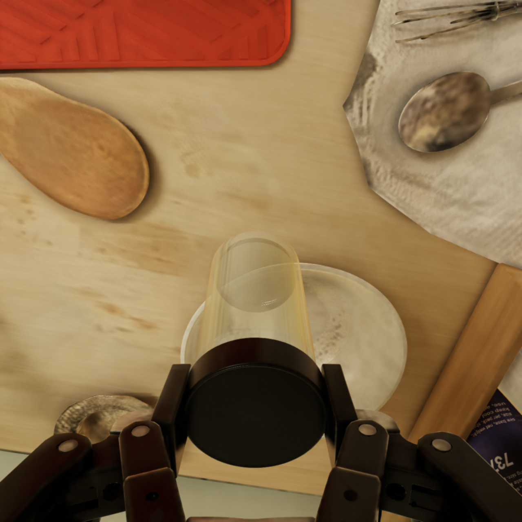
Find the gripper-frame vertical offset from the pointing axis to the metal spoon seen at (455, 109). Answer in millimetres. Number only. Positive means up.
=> 100
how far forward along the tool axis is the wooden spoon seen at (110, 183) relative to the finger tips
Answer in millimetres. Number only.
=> 135
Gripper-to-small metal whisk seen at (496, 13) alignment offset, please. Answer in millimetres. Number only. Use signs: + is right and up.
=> 125, 148
